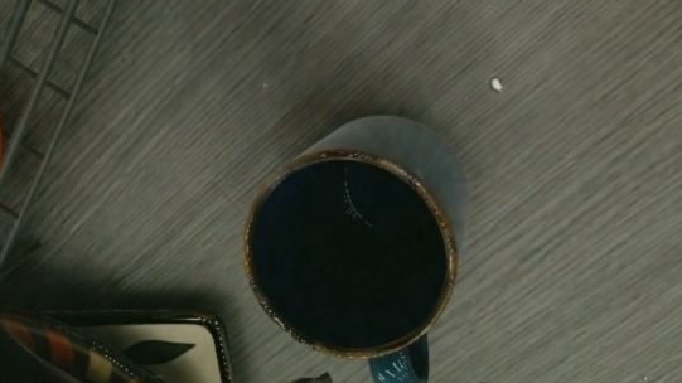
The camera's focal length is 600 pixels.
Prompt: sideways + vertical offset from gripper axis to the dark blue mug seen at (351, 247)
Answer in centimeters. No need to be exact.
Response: 2 left, then 6 down

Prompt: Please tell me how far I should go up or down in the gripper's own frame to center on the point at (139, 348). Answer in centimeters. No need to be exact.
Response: 12 down

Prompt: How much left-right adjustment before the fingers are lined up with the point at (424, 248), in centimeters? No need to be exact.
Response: 1 right

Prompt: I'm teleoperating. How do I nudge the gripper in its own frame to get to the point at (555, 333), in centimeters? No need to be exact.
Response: 7 right, then 10 down, then 12 forward

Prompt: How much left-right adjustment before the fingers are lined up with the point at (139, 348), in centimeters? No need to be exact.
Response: 11 left

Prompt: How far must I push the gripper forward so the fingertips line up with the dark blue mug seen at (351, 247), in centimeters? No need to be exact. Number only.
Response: 12

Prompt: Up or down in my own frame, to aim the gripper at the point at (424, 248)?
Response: down

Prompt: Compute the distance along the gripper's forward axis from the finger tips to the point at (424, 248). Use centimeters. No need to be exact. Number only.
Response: 12

